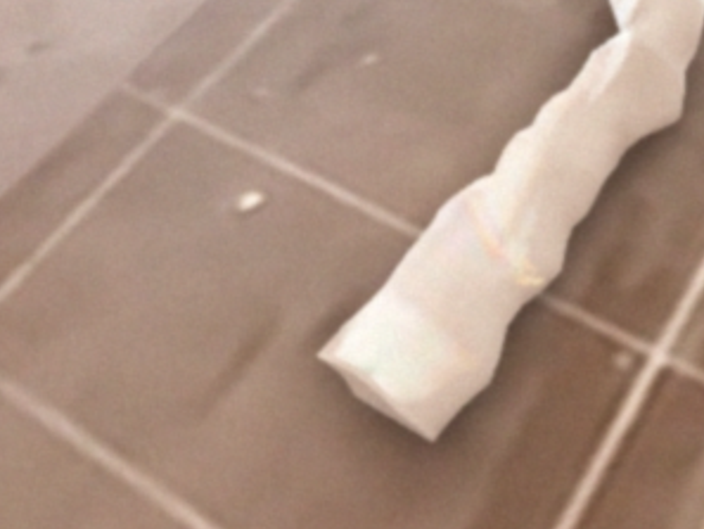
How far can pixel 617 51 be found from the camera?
313 mm

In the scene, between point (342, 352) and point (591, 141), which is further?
point (591, 141)

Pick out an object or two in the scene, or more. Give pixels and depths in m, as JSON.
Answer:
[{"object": "crumpled white paper roll", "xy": [420, 352], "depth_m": 0.272}]

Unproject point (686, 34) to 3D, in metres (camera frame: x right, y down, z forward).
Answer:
(0.123, -0.085, 0.315)

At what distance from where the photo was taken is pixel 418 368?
0.270m

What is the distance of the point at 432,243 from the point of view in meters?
0.296

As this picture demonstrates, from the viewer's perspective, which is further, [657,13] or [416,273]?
[657,13]

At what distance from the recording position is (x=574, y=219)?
0.977 ft

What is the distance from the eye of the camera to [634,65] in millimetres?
309

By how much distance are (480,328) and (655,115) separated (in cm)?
10.6

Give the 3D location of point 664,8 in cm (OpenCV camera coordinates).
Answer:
(11.7, -9.6, 31.9)

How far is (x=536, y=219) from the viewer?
295 millimetres

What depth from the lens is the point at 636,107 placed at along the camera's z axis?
30.7 centimetres

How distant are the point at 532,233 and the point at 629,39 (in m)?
0.085

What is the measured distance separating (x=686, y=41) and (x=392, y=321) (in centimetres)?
15.4

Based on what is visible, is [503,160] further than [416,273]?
Yes

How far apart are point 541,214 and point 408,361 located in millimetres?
71

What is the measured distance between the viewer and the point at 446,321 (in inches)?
10.84
